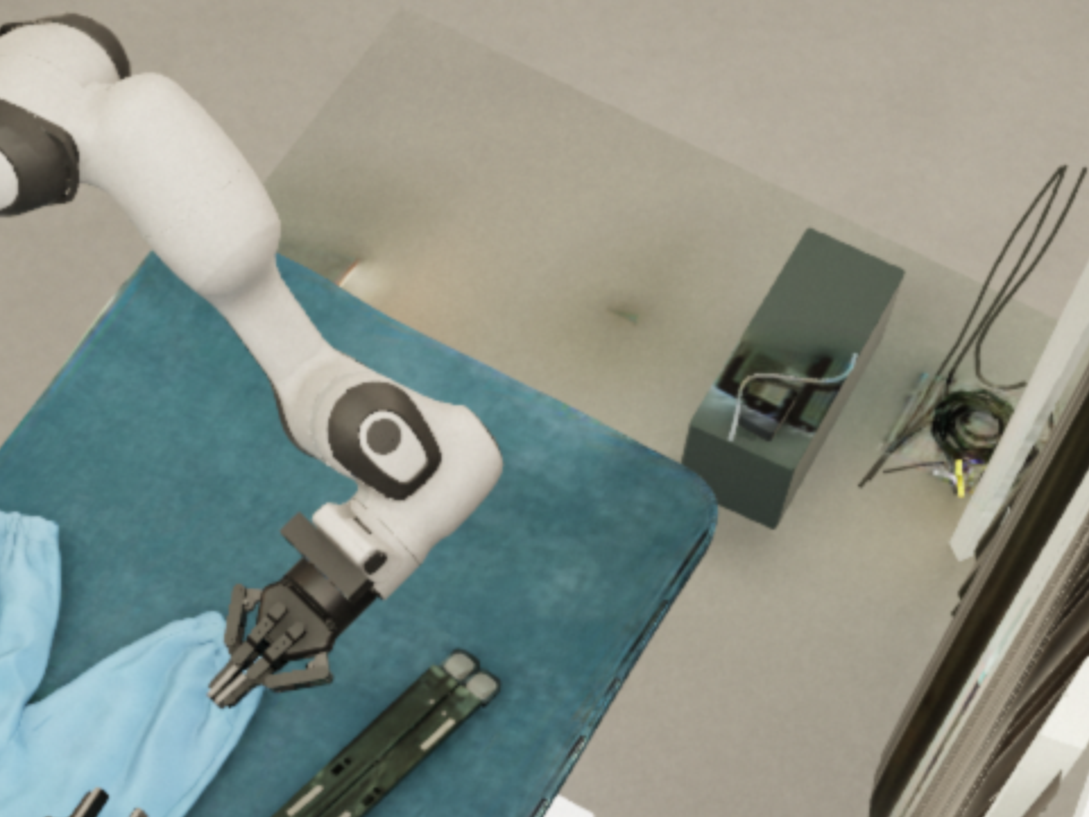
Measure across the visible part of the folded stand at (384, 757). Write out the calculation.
Physical span ≈ 6.5 cm
Endpoints: (360, 731), (403, 778)
Span in the image = √((403 − 360)² + (778 − 731)²) = 64 px
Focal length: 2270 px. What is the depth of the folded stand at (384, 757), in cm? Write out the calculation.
Depth = focal length × physical span ÷ span in the image = 2270 × 6.5 ÷ 64 = 230.5 cm
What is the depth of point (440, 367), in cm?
246.8
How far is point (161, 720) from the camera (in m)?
2.248
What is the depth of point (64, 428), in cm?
242.2
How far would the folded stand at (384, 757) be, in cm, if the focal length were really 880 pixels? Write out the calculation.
Depth = focal length × physical span ÷ span in the image = 880 × 6.5 ÷ 64 = 89.4 cm
